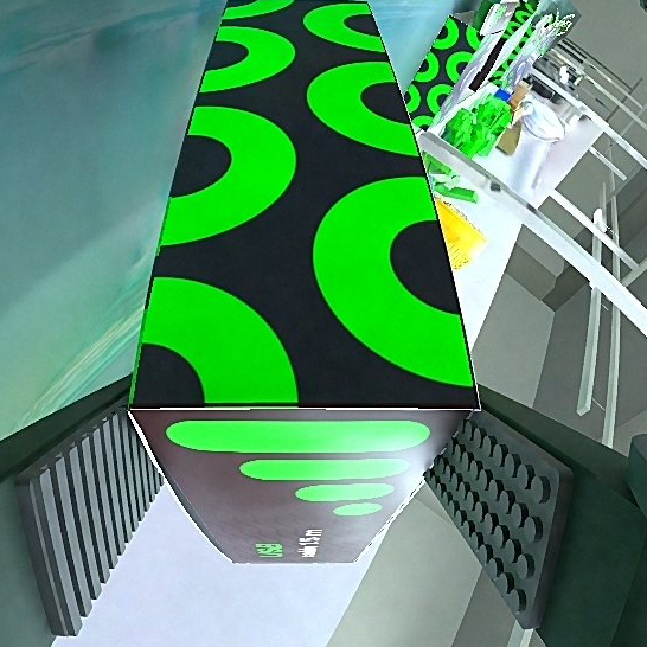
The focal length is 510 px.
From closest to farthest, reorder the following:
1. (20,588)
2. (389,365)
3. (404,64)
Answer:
(20,588)
(389,365)
(404,64)

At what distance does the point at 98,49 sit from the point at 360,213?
0.518ft

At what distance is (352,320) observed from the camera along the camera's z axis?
0.08m

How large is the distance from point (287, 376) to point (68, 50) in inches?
6.83

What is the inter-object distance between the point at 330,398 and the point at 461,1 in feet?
2.41

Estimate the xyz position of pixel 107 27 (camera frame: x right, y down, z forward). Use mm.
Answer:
(-84, -127, 174)

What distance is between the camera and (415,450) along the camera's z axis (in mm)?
89

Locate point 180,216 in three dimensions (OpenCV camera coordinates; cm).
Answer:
(-2.8, -2.2, 9.7)

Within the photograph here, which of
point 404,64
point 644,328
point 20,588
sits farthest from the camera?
point 644,328

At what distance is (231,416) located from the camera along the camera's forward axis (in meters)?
0.08

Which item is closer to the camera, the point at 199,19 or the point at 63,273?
the point at 199,19

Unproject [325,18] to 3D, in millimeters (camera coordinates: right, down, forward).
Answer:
(2, -114, 165)

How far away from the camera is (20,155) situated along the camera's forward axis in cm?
17.7

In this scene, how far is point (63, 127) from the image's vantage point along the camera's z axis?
0.625 feet

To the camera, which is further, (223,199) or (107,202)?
(107,202)

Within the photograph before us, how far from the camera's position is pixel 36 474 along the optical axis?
4.6cm

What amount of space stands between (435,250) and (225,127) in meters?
0.06

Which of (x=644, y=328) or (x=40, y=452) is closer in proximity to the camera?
(x=40, y=452)

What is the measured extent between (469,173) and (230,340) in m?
1.11

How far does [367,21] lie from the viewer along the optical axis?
16.6cm

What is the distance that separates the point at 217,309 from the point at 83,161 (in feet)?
0.60

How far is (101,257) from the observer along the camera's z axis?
288 millimetres

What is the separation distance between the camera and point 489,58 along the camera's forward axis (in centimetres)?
85.9
